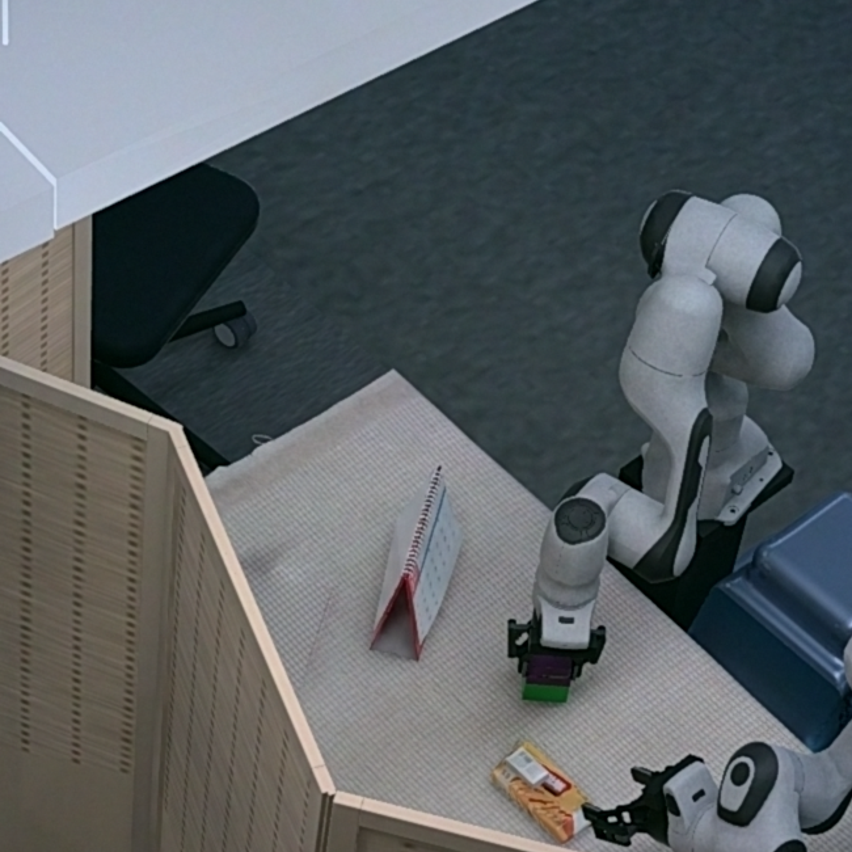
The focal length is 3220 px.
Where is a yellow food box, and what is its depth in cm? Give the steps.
Position in the image: (552, 815)
Edge pixels: (527, 812), (563, 773)
Size in the image = sqrt((563 - 527)^2 + (812 - 773)^2) = 53 px
Physical size ≈ 7.7 cm
Depth = focal length * physical size / size in the image = 3220 * 7.7 / 53 = 467.8 cm
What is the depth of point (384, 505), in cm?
471.9
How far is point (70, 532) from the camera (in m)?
3.70
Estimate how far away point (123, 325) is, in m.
5.21
